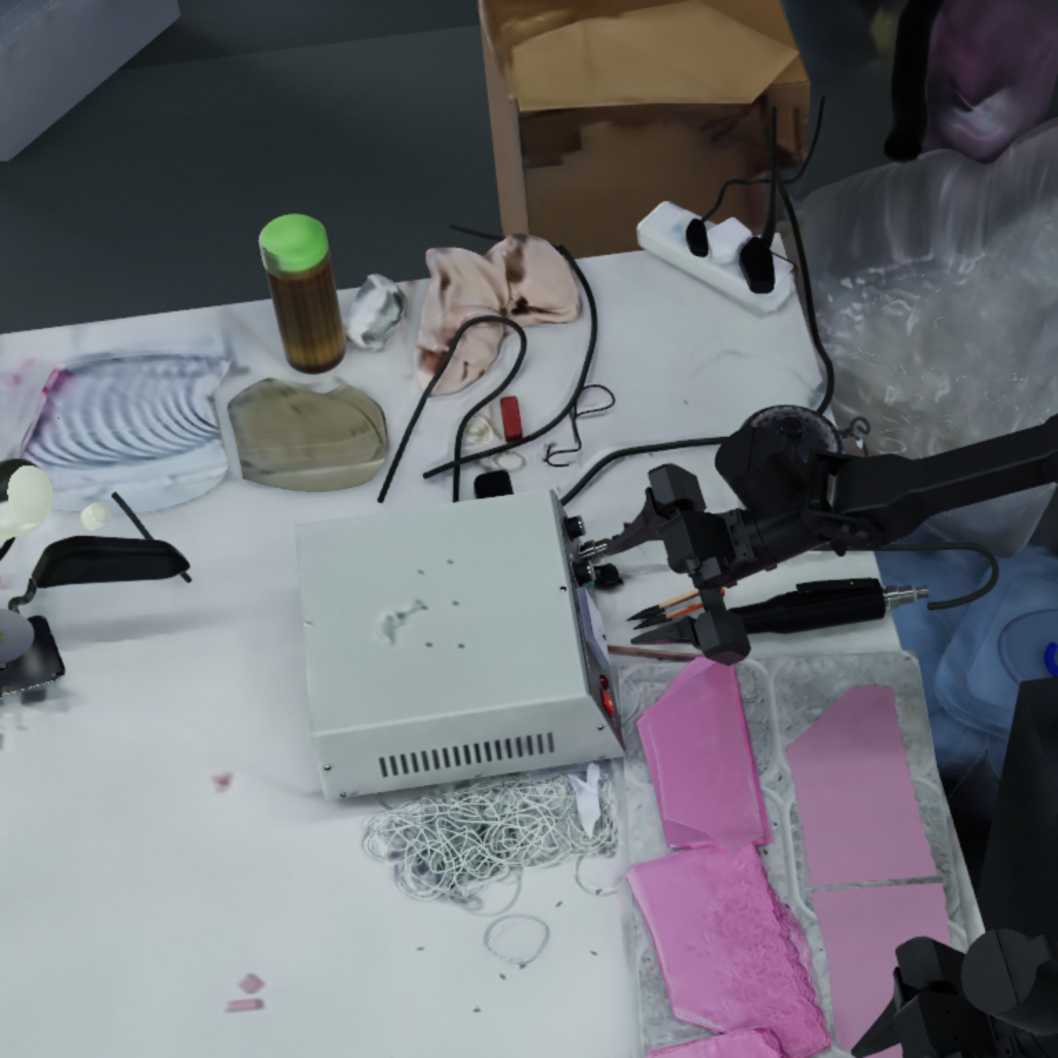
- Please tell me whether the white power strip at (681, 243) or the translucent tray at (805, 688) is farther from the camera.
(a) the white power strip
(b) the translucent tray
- a
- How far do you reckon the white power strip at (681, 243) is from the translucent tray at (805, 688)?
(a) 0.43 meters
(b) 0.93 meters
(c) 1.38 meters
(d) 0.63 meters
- d
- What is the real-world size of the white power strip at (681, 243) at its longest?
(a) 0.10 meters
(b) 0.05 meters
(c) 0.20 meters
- c
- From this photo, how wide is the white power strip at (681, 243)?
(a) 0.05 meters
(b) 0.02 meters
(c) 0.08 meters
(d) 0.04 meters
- c
